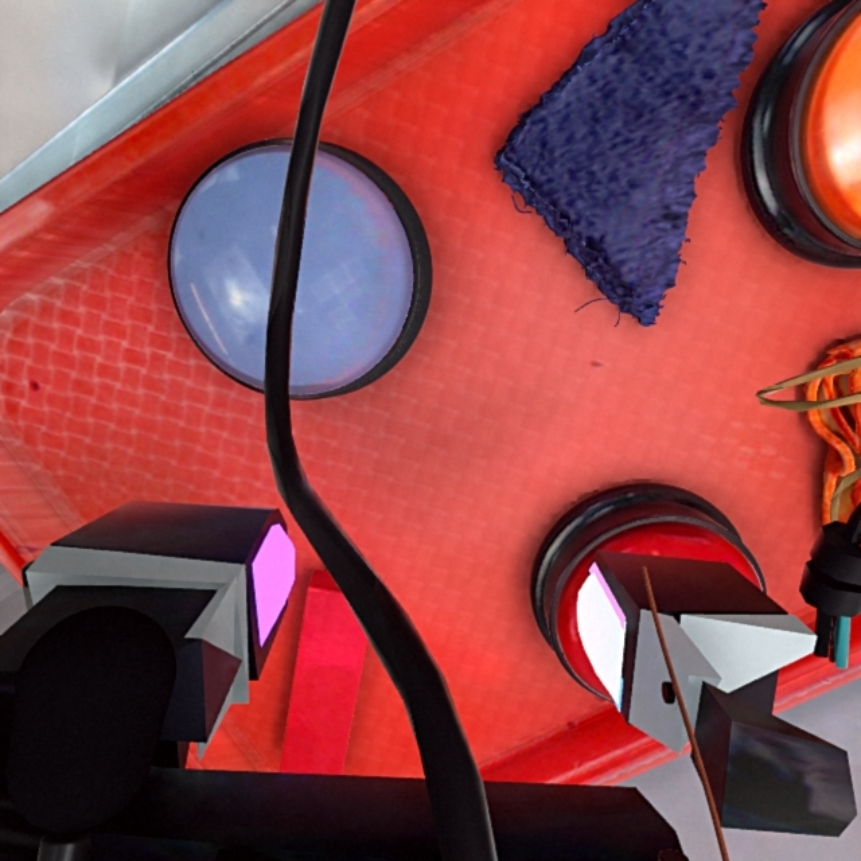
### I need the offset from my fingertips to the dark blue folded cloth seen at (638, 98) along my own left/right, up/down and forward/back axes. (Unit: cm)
6.0 centimeters right, 10.5 centimeters up and 8.9 centimeters forward

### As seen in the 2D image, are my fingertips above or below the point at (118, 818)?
above

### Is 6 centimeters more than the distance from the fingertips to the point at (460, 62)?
no

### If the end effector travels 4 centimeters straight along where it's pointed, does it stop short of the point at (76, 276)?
yes

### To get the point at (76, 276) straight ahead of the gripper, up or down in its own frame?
up

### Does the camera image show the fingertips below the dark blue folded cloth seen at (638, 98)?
yes

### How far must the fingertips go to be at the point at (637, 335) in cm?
~12.5 centimeters

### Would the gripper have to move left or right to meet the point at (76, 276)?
left

